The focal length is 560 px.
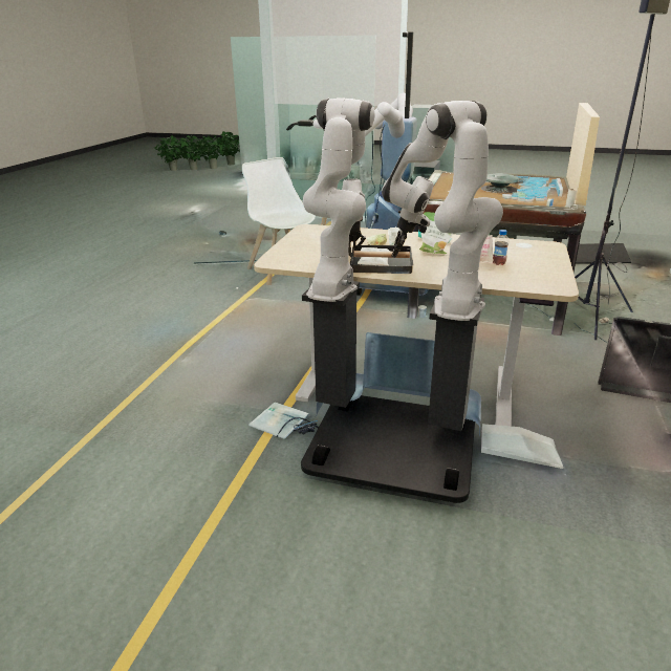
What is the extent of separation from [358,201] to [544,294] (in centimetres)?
83.1

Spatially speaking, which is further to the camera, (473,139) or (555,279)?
(555,279)

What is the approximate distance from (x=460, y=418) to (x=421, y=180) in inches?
38.00

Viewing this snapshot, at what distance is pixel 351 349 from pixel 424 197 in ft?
2.26

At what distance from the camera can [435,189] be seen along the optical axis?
3657 mm

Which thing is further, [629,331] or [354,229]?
[629,331]

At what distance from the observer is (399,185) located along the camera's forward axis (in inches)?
86.12

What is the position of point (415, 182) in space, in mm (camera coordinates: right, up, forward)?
(323, 615, 2249)

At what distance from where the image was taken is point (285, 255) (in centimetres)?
263.4

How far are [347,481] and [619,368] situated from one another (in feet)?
5.30

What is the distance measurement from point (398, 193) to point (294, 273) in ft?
1.91

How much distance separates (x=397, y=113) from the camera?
11.277 ft

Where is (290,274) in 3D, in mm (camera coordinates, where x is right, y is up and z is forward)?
(-197, 271, 2463)

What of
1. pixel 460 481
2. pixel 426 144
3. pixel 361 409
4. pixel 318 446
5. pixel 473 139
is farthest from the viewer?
pixel 361 409

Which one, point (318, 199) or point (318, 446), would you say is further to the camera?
point (318, 446)

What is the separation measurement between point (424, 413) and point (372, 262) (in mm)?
748

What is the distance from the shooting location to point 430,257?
258.9cm

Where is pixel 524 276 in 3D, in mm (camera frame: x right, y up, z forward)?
(804, 252, 2371)

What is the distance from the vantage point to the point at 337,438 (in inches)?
96.87

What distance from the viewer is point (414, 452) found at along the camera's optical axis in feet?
7.79

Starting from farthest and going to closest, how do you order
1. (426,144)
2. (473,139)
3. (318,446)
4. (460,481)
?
(318,446) > (460,481) > (426,144) > (473,139)

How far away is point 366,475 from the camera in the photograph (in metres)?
2.25

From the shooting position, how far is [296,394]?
9.389ft
